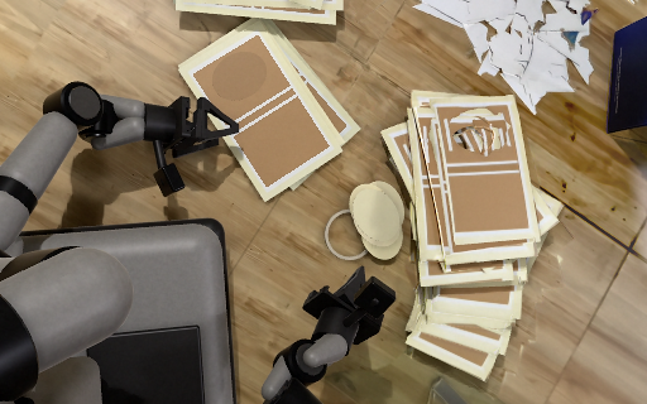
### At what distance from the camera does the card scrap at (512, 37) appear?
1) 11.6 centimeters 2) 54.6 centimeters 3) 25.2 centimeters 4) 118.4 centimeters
4

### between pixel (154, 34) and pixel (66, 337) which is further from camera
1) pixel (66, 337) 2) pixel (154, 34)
2

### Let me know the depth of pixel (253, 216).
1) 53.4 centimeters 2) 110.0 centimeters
2

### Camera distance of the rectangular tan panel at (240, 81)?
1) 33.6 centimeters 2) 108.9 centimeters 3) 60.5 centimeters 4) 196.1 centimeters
2

